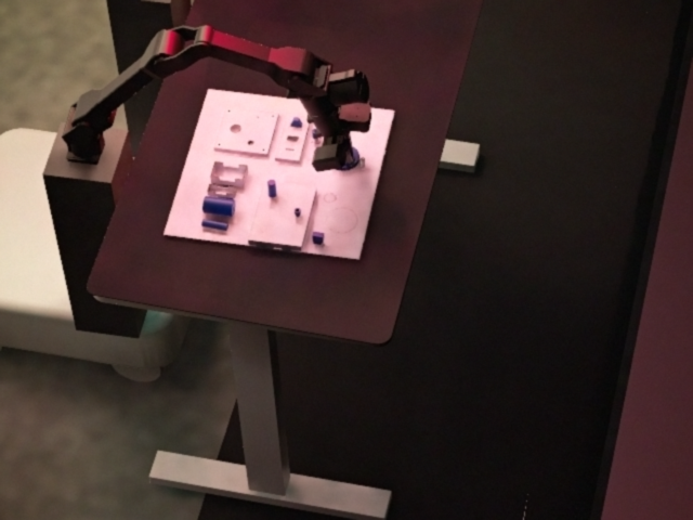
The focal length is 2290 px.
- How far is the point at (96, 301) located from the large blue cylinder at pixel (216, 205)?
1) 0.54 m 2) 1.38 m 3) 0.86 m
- 1
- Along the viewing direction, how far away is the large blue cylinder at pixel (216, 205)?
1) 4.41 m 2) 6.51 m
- 1
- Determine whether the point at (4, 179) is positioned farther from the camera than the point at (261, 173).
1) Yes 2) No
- 1
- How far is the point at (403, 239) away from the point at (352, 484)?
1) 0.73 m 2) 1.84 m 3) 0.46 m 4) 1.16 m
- 1
